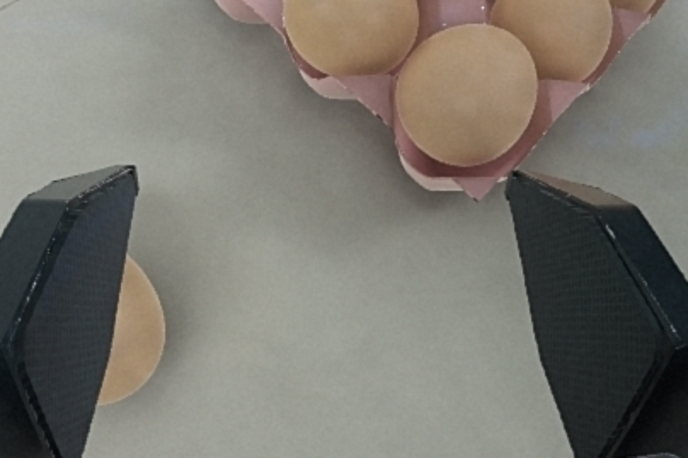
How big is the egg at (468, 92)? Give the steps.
Physical span ≈ 4.4 cm
Edges: (416, 144), (520, 41)
Apparent span = √((520 - 416)² + (144 - 41)²) = 146 px
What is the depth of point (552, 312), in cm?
8.8
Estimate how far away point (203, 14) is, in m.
0.258
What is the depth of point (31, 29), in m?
0.256
